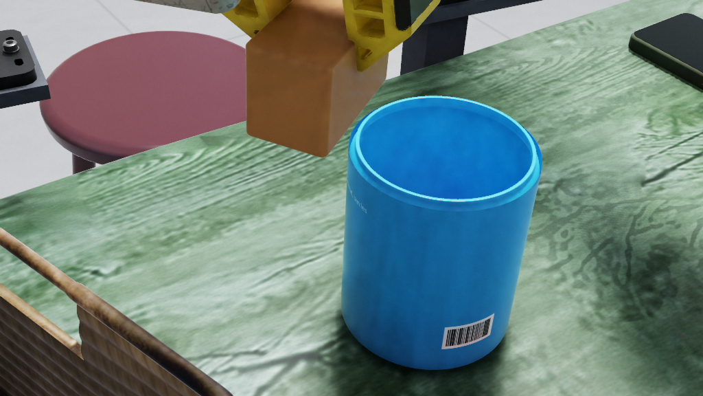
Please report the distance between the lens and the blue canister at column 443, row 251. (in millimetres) 431mm
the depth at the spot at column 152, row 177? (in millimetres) 609mm
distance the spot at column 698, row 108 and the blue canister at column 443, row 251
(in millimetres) 365mm
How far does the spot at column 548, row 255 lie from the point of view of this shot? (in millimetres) 564mm
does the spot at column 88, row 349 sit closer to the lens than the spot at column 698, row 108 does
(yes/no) yes
